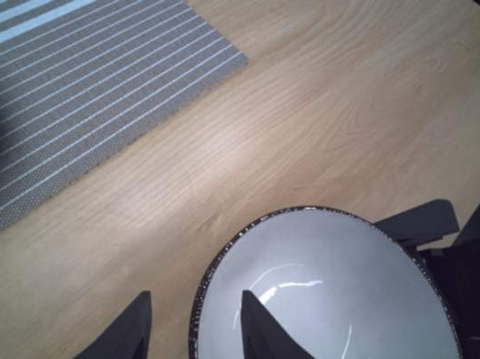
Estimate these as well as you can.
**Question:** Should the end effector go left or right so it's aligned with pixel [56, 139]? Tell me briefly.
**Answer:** To reach pixel [56, 139], the hand has to go left.

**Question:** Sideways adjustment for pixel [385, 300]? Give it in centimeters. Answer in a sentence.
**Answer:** The arm's lateral step to align the jaws with pixel [385, 300] is 10.0 centimeters right.

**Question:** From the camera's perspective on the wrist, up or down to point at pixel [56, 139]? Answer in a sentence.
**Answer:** For pointing at pixel [56, 139], the required shift in the wrist image is up.

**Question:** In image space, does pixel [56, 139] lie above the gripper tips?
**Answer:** Yes.

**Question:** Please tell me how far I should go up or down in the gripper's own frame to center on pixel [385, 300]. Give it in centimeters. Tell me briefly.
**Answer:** The gripper should go 3.3 centimeters down.

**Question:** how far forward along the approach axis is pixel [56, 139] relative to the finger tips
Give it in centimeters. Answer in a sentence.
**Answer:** The axial distance from the jaws to pixel [56, 139] is 14.0 centimeters.

